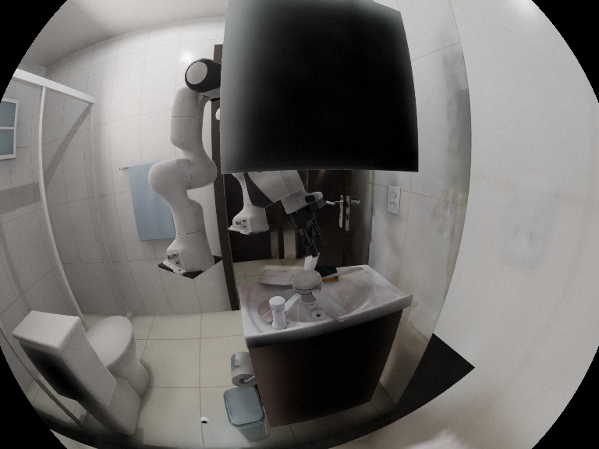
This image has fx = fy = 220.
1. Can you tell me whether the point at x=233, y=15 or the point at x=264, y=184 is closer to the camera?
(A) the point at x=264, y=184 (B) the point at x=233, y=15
B
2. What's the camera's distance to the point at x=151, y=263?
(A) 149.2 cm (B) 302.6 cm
A
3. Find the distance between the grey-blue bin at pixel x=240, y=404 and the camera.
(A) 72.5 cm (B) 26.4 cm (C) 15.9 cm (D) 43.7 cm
A
